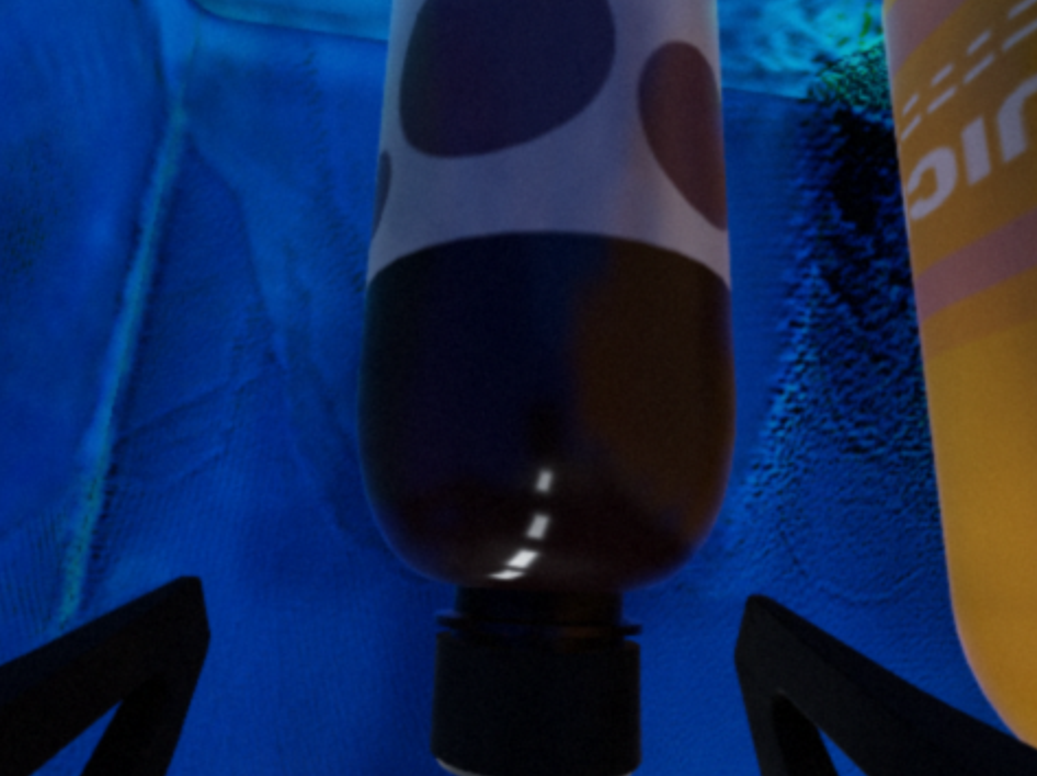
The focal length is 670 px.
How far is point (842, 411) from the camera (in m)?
0.219
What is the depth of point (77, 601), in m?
0.178
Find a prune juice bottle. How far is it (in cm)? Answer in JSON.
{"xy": [522, 200], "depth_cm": 9.4}
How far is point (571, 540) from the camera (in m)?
0.089
